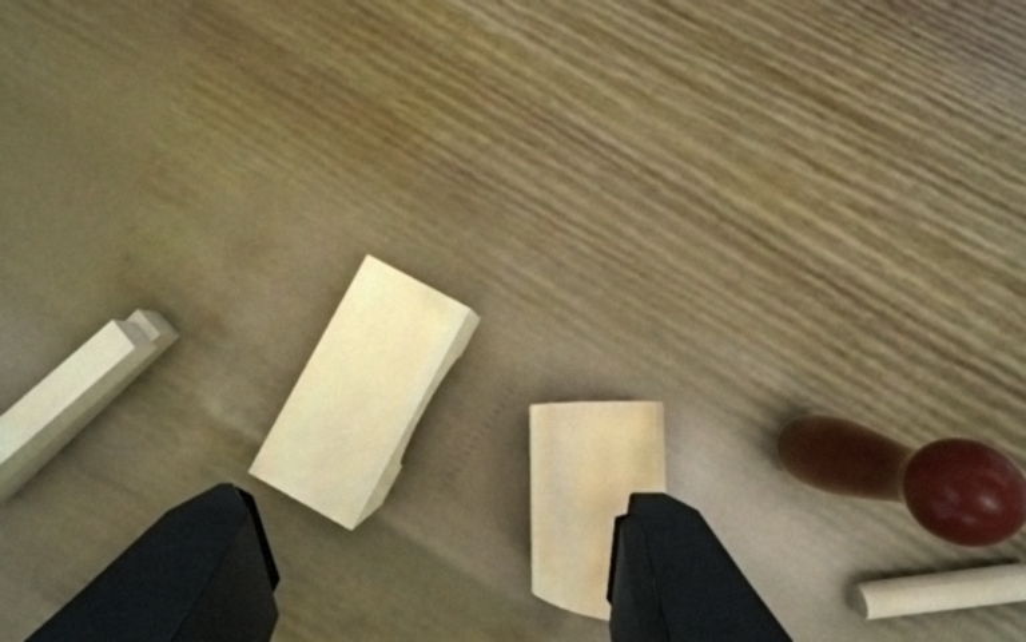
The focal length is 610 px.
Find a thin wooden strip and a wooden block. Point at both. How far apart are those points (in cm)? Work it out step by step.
Thin wooden strip: at (66, 407), depth ≈ 15.9 cm
Wooden block: at (338, 467), depth ≈ 14.6 cm
Gap across the image ≈ 7.6 cm
Depth gap = 15.9 - 14.6 = 1.3 cm
Total distance = √(gap across the image² + depth gap²) = √(7.6² + 1.3²) = 7.7 cm
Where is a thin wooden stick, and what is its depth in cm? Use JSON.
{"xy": [913, 590], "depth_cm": 15.8}
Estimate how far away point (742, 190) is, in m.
0.18
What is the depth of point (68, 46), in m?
0.19
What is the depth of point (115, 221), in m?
0.18
